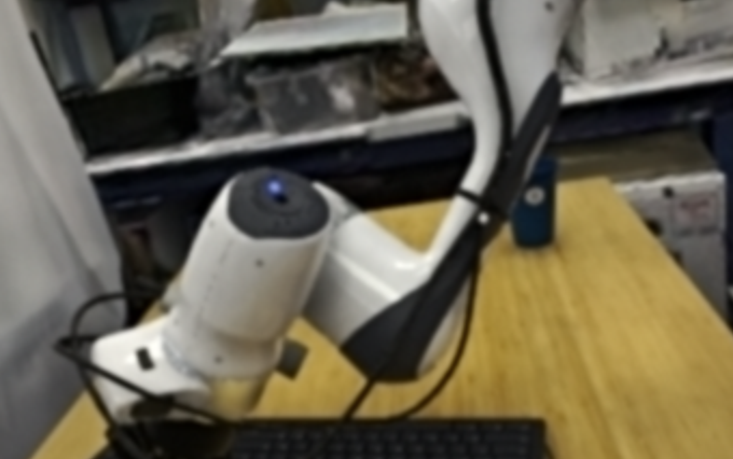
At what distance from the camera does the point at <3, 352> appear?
Approx. 1.29 m

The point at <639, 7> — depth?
Approx. 1.60 m

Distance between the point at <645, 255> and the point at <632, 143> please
Approx. 0.74 m

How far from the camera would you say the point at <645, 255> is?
Approx. 1.03 m

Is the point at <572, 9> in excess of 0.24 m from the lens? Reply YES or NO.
YES

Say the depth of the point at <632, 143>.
Approx. 1.70 m

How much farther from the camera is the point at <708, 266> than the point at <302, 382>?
Approx. 0.60 m

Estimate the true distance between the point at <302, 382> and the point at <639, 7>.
Approx. 1.16 m

